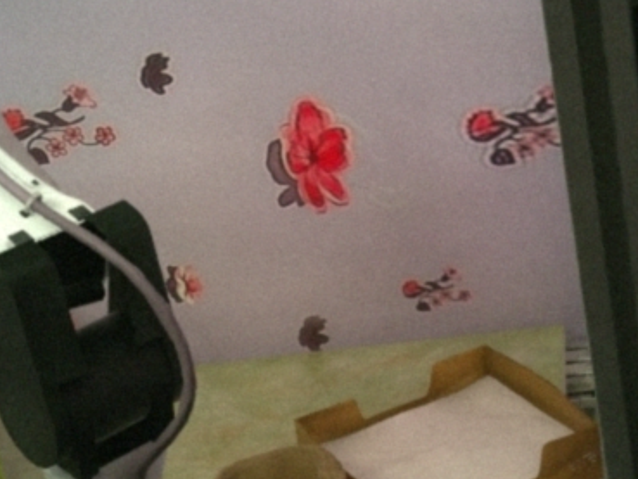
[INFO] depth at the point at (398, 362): 1.83 m
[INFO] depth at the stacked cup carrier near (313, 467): 1.54 m
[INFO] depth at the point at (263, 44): 1.76 m
